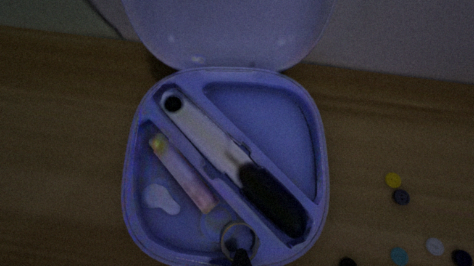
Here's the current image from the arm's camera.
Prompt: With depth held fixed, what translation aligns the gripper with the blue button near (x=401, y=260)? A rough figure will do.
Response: 0.11 m to the right, 0.04 m down.

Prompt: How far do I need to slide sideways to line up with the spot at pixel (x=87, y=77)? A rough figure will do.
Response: 0.13 m to the left.

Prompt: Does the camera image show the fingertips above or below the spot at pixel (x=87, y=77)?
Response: Below.

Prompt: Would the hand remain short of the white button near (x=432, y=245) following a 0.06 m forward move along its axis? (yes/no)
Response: No.

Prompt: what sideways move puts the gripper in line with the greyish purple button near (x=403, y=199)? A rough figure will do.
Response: 0.12 m to the right.

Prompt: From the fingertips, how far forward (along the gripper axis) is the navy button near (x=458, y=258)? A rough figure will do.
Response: 0.03 m.

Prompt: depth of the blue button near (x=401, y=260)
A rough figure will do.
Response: 0.14 m.

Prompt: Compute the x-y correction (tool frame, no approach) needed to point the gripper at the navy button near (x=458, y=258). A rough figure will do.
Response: 0.15 m to the right, 0.04 m down.

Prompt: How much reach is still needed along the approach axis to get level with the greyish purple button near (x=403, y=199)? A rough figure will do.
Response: 0.05 m.

